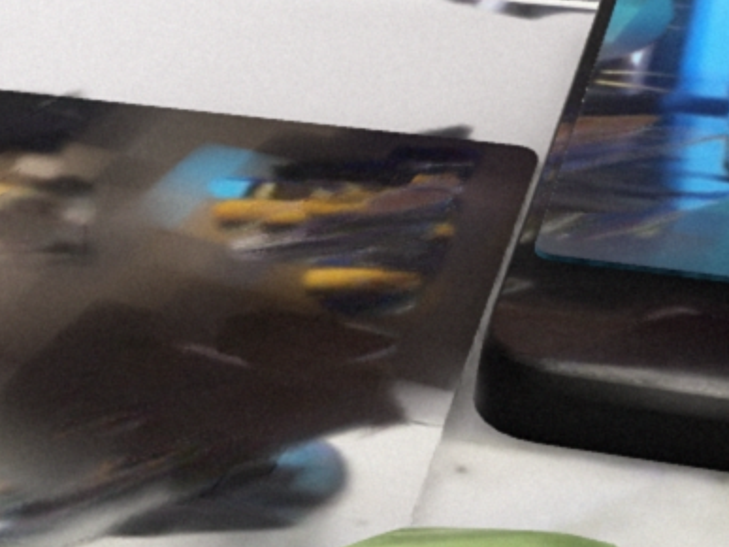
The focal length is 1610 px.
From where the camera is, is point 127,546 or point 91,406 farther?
point 91,406

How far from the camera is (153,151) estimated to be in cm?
58.4

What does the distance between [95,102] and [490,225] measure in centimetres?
17.2

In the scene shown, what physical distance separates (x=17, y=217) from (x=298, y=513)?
182 millimetres

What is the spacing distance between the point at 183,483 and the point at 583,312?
12.2 centimetres

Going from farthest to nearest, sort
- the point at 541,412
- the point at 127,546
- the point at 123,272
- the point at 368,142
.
the point at 368,142 > the point at 123,272 > the point at 541,412 > the point at 127,546

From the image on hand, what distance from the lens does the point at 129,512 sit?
422mm

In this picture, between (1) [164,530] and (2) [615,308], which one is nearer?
(1) [164,530]

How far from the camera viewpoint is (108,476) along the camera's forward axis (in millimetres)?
434

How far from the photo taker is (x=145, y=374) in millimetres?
472

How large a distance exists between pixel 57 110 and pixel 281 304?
160 mm

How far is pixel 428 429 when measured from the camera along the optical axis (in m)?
0.45

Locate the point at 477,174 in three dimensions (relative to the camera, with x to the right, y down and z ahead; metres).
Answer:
(0.039, -0.034, 0.566)

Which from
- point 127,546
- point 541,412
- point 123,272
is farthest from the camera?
point 123,272

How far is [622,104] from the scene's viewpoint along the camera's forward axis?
1.816 feet

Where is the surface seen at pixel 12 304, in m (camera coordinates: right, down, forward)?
(-0.111, 0.010, 0.504)

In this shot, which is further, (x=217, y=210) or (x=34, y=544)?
(x=217, y=210)

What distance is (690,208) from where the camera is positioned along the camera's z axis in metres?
0.50

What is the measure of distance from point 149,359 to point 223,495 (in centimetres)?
6.7

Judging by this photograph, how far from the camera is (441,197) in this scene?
55.4cm

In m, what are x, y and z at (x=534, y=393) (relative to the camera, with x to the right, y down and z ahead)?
(0.046, 0.033, 0.441)

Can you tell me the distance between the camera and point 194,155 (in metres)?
0.58

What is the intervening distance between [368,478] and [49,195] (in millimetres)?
188
